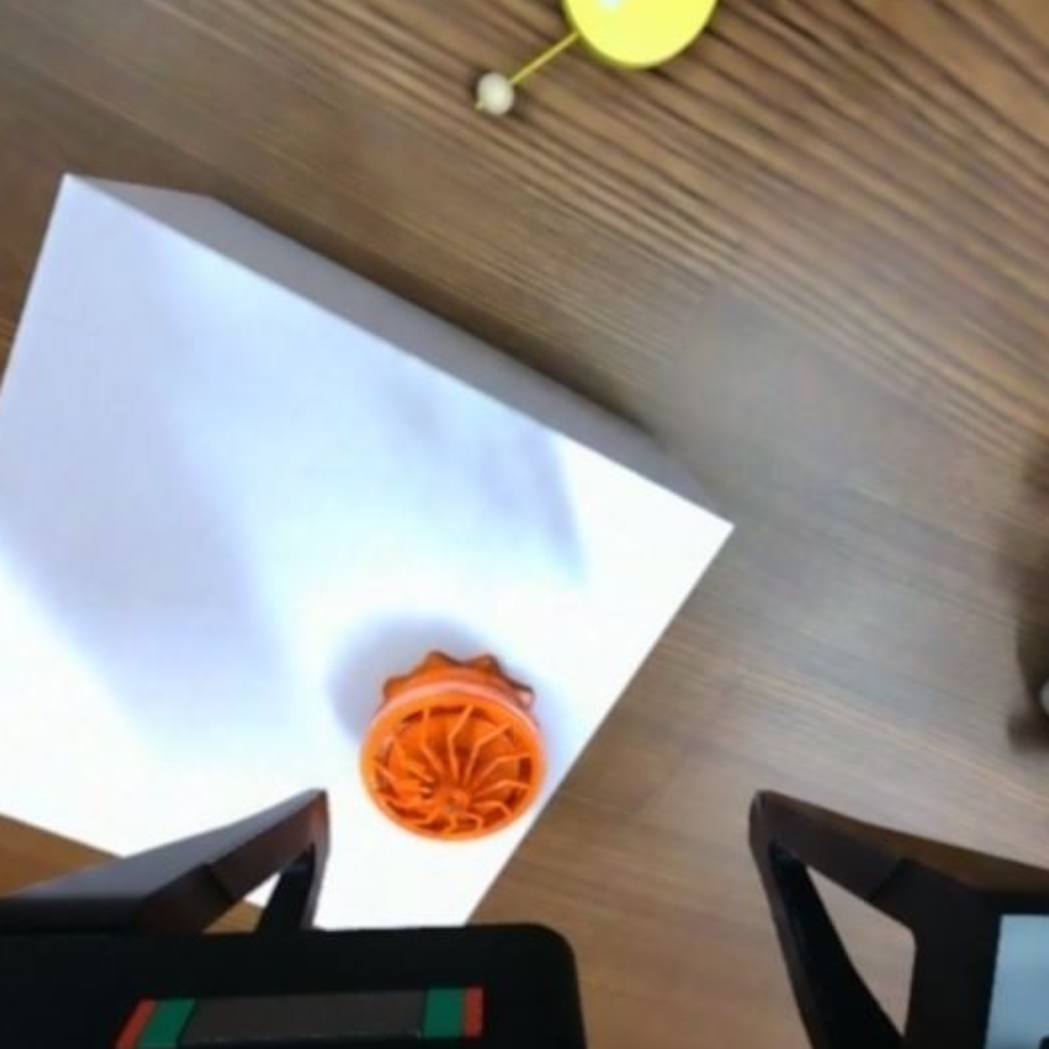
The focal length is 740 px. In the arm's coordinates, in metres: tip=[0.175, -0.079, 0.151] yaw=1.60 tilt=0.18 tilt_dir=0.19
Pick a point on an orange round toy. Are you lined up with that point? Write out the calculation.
Orange round toy: at (422, 759)
Going straight down, the gripper lands at: (527, 670)
Error right in the picture ≈ -0.029 m
Error up in the picture ≈ -0.014 m
Picture right, in the arm's axes = (cos(yaw), sin(yaw)) = (cos(1.60), sin(1.60)) = (-0.029, 1.000)
Picture up, in the arm's axes = (-sin(yaw), cos(yaw)) = (-1.000, -0.029)
Move = error right · picture right + error up · picture up = -0.029 · (-0.029, 1.000) + (-0.014) · (-1.000, -0.029) = (0.015, -0.029) m
New position = tip + move = (0.175, -0.079) + (0.015, -0.029) = (0.190, -0.108) m
Distance to move = √(0.015² + (-0.029)²) = 0.033 m
Lined up (within 0.02 m)? 0.033 ≥ 0.02, so no
